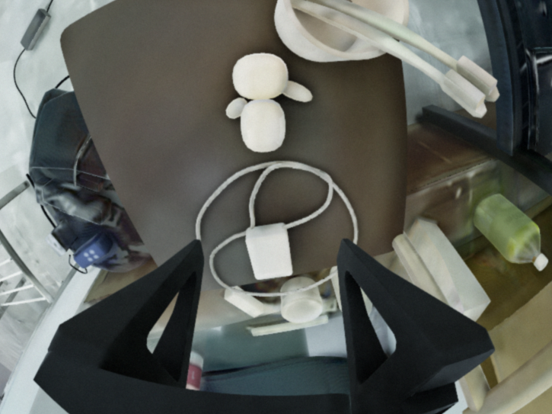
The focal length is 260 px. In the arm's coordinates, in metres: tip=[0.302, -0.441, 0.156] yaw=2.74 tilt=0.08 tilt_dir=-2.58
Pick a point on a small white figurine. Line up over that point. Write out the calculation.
Small white figurine: at (267, 79)
Spot straight below the gripper: (263, 147)
Error right in the picture ≈ 0.002 m
Error up in the picture ≈ 0.069 m
Picture right, in the arm's axes = (cos(yaw), sin(yaw)) = (cos(2.74), sin(2.74)) = (-0.920, 0.391)
Picture up, in the arm's axes = (-sin(yaw), cos(yaw)) = (-0.391, -0.920)
Move = error right × picture right + error up × picture up = 0.002 × (-0.920, 0.391) + 0.069 × (-0.391, -0.920) = (-0.029, -0.063) m
New position = tip + move = (0.302, -0.441) + (-0.029, -0.063) = (0.273, -0.504) m
Distance to move = √((-0.029)² + (-0.063)²) = 0.069 m
Lined up before the move (within 0.02 m)? 0.069 ≥ 0.02, so no
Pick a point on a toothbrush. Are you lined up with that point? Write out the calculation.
Toothbrush: at (466, 69)
Spot straight below the gripper: (263, 147)
Error right in the picture ≈ 0.098 m
Error up in the picture ≈ 0.093 m
Picture right, in the arm's axes = (cos(yaw), sin(yaw)) = (cos(2.74), sin(2.74)) = (-0.920, 0.391)
Picture up, in the arm's axes = (-sin(yaw), cos(yaw)) = (-0.391, -0.920)
Move = error right × picture right + error up × picture up = 0.098 × (-0.920, 0.391) + 0.093 × (-0.391, -0.920) = (-0.127, -0.047) m
New position = tip + move = (0.302, -0.441) + (-0.127, -0.047) = (0.175, -0.488) m
Distance to move = √((-0.127)² + (-0.047)²) = 0.135 m
Lined up (within 0.02 m)? 0.135 ≥ 0.02, so no
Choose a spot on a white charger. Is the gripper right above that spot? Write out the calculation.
White charger: at (263, 250)
Spot straight below the gripper: (263, 147)
Error right in the picture ≈ 0.000 m
Error up in the picture ≈ -0.113 m
Picture right, in the arm's axes = (cos(yaw), sin(yaw)) = (cos(2.74), sin(2.74)) = (-0.920, 0.391)
Picture up, in the arm's axes = (-sin(yaw), cos(yaw)) = (-0.391, -0.920)
Move = error right × picture right + error up × picture up = 0.000 × (-0.920, 0.391) + (-0.113) × (-0.391, -0.920) = (0.044, 0.104) m
New position = tip + move = (0.302, -0.441) + (0.044, 0.104) = (0.346, -0.337) m
Distance to move = √(0.044² + 0.104²) = 0.113 m
Lined up (within 0.02 m)? 0.113 ≥ 0.02, so no
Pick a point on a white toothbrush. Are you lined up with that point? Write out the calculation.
White toothbrush: at (468, 94)
Spot straight below the gripper: (263, 147)
Error right in the picture ≈ 0.094 m
Error up in the picture ≈ 0.080 m
Picture right, in the arm's axes = (cos(yaw), sin(yaw)) = (cos(2.74), sin(2.74)) = (-0.920, 0.391)
Picture up, in the arm's axes = (-sin(yaw), cos(yaw)) = (-0.391, -0.920)
Move = error right × picture right + error up × picture up = 0.094 × (-0.920, 0.391) + 0.080 × (-0.391, -0.920) = (-0.118, -0.037) m
New position = tip + move = (0.302, -0.441) + (-0.118, -0.037) = (0.184, -0.478) m
Distance to move = √((-0.118)² + (-0.037)²) = 0.124 m
Lined up (within 0.02 m)? 0.124 ≥ 0.02, so no
